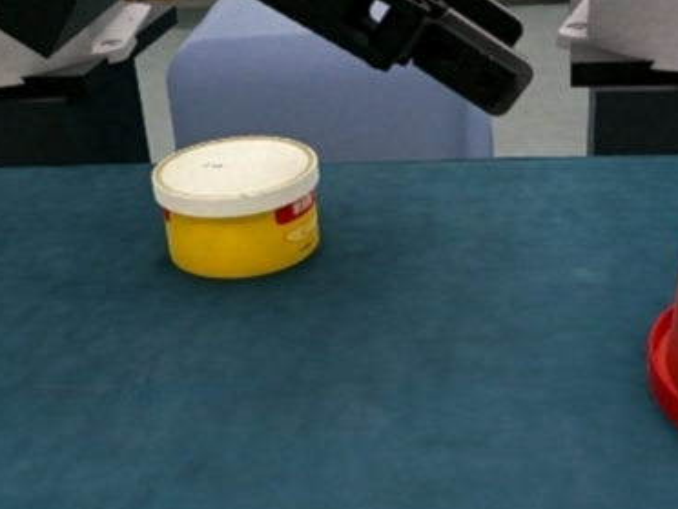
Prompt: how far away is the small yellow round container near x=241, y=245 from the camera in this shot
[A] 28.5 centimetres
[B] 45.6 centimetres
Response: [B]

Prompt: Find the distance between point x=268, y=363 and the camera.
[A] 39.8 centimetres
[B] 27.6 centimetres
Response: [A]

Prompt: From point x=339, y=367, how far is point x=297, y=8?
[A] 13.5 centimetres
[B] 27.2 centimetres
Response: [A]

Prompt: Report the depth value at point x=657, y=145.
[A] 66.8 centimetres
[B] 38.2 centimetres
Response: [A]

